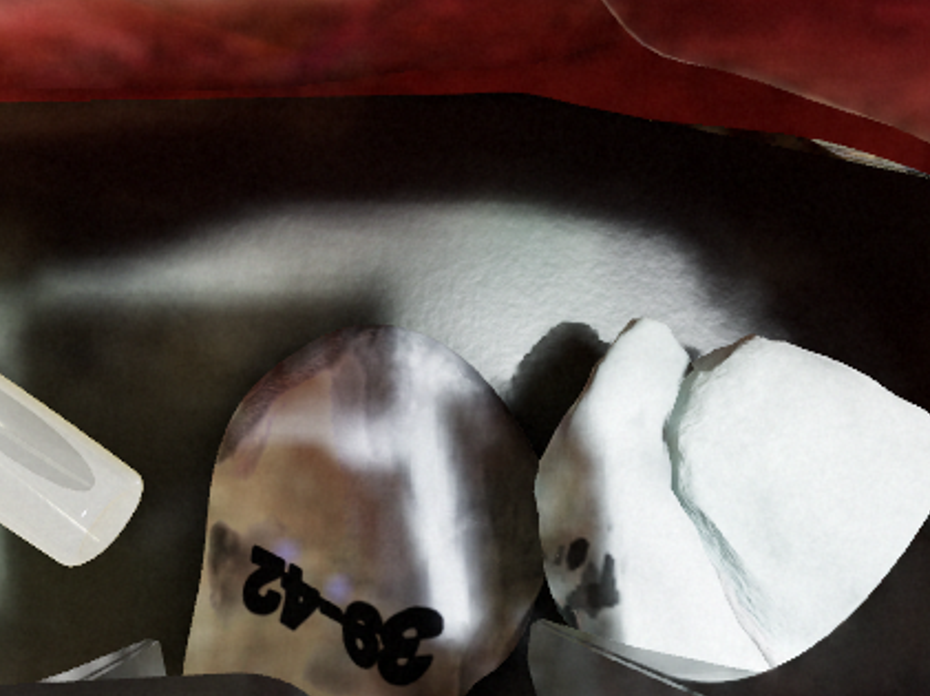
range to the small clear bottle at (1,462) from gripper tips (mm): 93
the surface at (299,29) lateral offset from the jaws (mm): left 8
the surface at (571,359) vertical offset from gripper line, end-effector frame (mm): up 28
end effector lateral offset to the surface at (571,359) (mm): right 61
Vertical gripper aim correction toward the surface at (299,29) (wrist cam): up
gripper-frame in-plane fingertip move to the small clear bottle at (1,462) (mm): left 81, up 16
